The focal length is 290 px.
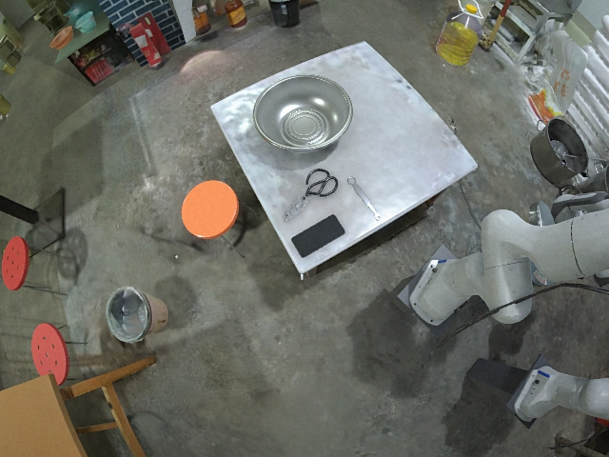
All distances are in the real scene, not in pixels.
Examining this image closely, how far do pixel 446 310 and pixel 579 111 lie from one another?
5.955ft

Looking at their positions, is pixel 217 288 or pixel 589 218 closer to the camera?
pixel 589 218

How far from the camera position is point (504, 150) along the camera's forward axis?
1493mm

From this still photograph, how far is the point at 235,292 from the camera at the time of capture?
4.501 ft

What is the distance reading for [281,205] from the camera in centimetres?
97.1

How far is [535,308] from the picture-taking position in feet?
4.043

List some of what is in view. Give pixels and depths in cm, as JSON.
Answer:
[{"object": "large steel bowl", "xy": [298, 126], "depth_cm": 104.7}, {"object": "black phone", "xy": [328, 231], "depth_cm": 92.6}, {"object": "black-handled scissors", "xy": [297, 204], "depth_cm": 95.8}, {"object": "steel stockpot", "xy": [559, 128], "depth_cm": 135.3}, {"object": "orange stool", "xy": [214, 207], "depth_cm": 113.0}, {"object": "yellow oil bottle", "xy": [462, 31], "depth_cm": 138.6}]

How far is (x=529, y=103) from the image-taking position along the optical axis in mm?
1567

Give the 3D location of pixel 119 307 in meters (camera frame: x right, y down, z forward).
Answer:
(-0.917, 0.394, 1.191)

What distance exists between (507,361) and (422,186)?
3.680 feet

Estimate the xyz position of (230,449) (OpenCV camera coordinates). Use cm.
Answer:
(-38.0, 114.1, 115.1)

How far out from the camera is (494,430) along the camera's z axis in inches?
42.14

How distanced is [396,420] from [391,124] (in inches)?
53.38

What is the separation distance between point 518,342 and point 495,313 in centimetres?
112.2

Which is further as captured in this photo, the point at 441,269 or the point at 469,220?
the point at 469,220

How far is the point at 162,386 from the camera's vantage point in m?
1.255

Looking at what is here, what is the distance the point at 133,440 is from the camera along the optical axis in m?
0.818
